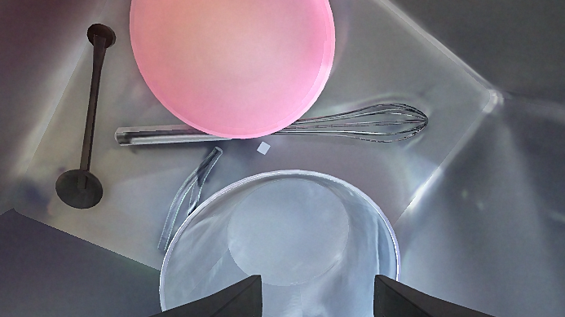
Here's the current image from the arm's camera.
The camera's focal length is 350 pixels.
### TCP to the metal whisk at (425, 121), side/vertical/depth components? No need to be exact. Reply in plain English.
The gripper-frame move from the fingertips to the metal whisk at (425, 121) is 13 cm right, 3 cm up and 32 cm forward.

### TCP to the spot at (439, 113), side/vertical/depth components? No need to be exact. Reply in plain English.
The gripper-frame move from the fingertips to the spot at (439, 113) is 16 cm right, 3 cm up and 34 cm forward.

### TCP to the spot at (170, 61), side/vertical/depth components? No need to be exact. Reply in plain English.
The gripper-frame move from the fingertips to the spot at (170, 61) is 15 cm left, 9 cm up and 27 cm forward.

### How far ahead, along the approach direction, is the dark brown spoon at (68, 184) from the gripper fingers? No need to be exact. Reply in plain English.
The dark brown spoon lies ahead of the gripper tips, along the gripper axis, by 27 cm.

### How far is the spot at (64, 218) in front of your fingers, counting only the direction they point? No need to be exact. Reply in plain English.
The approach-axis offset between the TCP and the spot at (64, 218) is 29 cm.

### In order to align with the dark brown spoon, should the arm translate left or right? Reply in plain English.
To line up with the dark brown spoon, the gripper must shift left.

### I need to line up with the spot at (64, 218). How far sideways? No need to be exact. Reply in plain English.
Measured sideways from the fingers, the position of the spot at (64, 218) is 30 cm left.

